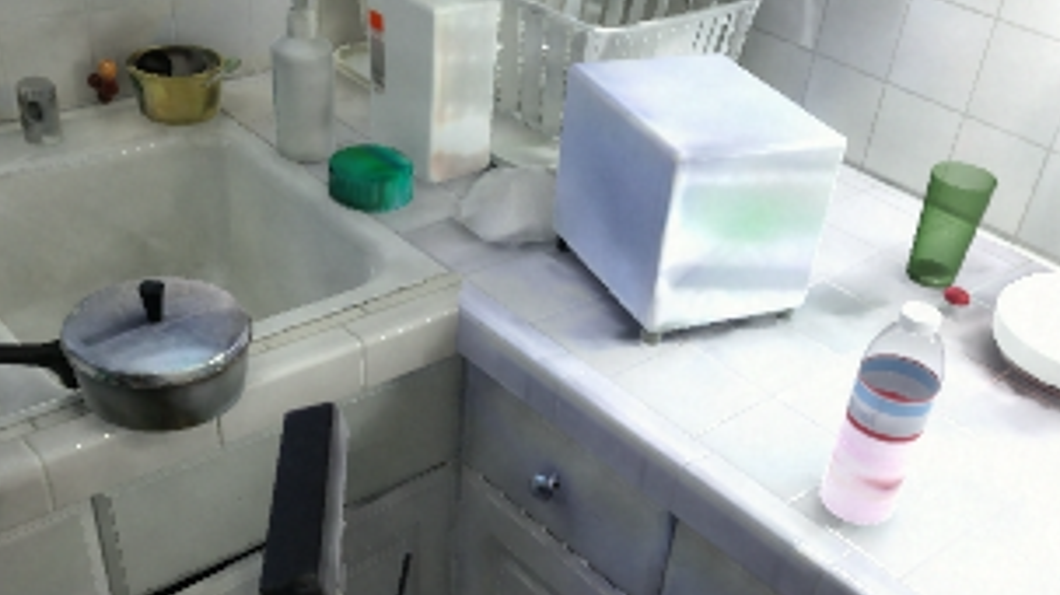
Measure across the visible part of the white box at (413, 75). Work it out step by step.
True size ~ 14.6 cm
Edges: (371, 75), (492, 75)
Size in pixels = 492 - 371 = 121 px
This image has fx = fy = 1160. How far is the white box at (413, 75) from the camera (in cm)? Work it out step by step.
Depth = focal length * true size / size in pixels = 1160 * 14.6 / 121 = 140.0 cm
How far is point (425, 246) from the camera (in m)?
1.270
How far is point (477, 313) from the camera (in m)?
1.170
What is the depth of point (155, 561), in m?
1.106
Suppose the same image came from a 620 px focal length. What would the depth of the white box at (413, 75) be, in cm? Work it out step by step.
Depth = focal length * true size / size in pixels = 620 * 14.6 / 121 = 74.8 cm
